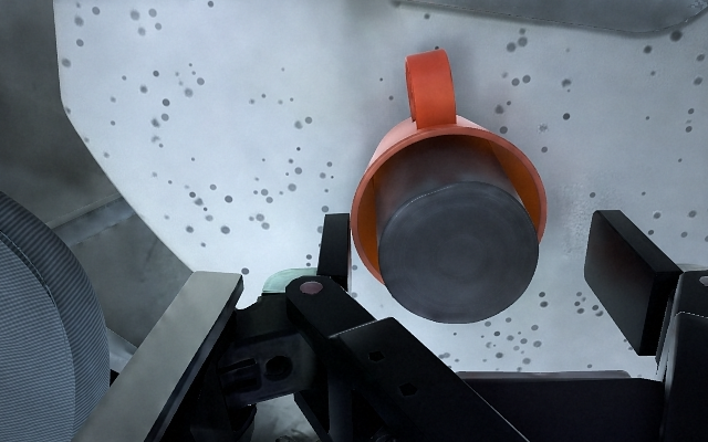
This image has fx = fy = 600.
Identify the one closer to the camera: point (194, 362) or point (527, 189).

point (194, 362)

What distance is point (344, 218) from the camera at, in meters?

0.155

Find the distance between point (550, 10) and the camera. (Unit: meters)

0.189

